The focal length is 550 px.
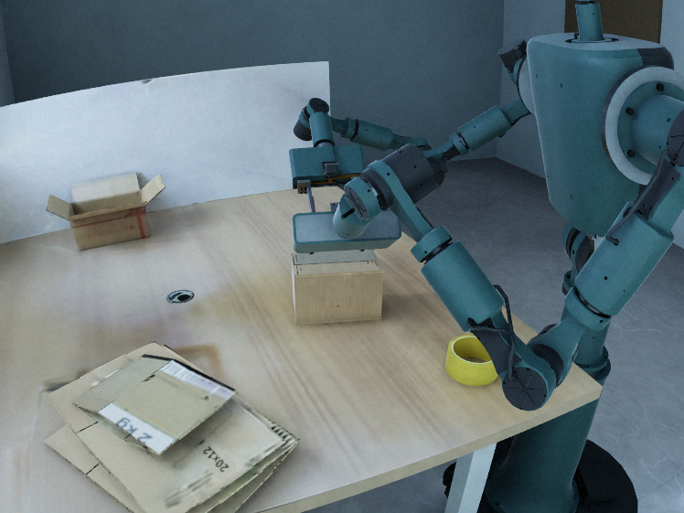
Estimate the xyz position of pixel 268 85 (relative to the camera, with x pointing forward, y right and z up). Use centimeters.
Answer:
(161.6, -21.4, 52.1)

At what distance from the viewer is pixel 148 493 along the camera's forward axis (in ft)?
1.943

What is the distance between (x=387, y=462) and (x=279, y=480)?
15.0 cm

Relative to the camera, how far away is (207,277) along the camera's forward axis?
1.213 metres

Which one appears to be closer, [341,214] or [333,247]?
[341,214]

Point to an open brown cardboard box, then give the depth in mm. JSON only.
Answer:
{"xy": [122, 209], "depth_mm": 1363}

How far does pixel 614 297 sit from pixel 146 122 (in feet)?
4.433

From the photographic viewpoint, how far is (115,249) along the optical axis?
53.76 inches

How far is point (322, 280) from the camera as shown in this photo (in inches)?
39.45

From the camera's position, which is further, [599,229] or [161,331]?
[161,331]

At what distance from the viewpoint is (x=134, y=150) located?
1521 mm

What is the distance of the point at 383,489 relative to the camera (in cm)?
158.1

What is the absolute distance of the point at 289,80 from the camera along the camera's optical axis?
1.637 m

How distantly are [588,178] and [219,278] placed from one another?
0.793 m

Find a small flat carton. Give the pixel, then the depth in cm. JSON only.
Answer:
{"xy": [145, 398], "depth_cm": 71.5}

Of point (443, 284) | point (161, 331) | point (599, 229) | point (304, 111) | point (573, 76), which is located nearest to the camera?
point (443, 284)

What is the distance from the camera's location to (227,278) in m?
1.209

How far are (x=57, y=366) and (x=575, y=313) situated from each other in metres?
0.853

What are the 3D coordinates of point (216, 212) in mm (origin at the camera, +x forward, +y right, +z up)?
(1588, -365, 132)
